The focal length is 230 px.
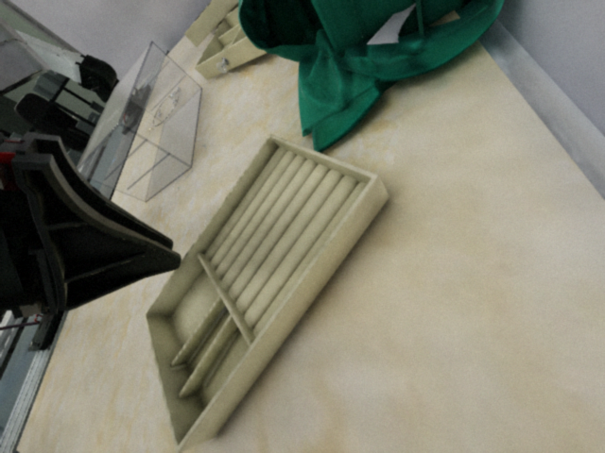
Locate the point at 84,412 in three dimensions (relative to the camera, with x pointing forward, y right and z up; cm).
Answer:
(28.7, -27.1, -23.2)

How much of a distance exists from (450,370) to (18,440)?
2.125 feet

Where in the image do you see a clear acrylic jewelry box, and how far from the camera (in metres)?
(114, 155), 0.335 metres

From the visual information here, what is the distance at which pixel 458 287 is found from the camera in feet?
0.421

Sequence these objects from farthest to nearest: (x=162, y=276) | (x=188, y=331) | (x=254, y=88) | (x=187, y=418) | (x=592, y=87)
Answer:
(x=254, y=88) → (x=162, y=276) → (x=188, y=331) → (x=187, y=418) → (x=592, y=87)

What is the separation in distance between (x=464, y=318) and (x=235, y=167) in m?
0.280

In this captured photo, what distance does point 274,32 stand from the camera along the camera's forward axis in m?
0.271

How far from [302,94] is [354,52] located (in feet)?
0.198

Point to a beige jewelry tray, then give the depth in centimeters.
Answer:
[284, 251], 18.4 centimeters

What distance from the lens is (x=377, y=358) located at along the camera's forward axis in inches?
5.39

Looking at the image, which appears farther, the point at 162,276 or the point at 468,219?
the point at 162,276

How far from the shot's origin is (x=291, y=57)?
24.7 centimetres

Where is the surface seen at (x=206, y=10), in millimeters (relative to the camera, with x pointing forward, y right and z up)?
(471, -196, 441)

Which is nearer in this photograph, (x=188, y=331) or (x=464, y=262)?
(x=464, y=262)

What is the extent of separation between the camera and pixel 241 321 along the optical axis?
0.177 metres

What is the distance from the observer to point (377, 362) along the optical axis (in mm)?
136

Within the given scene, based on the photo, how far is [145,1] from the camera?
2.526ft

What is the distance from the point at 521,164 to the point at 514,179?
1.0 centimetres

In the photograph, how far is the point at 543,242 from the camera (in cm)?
11.6
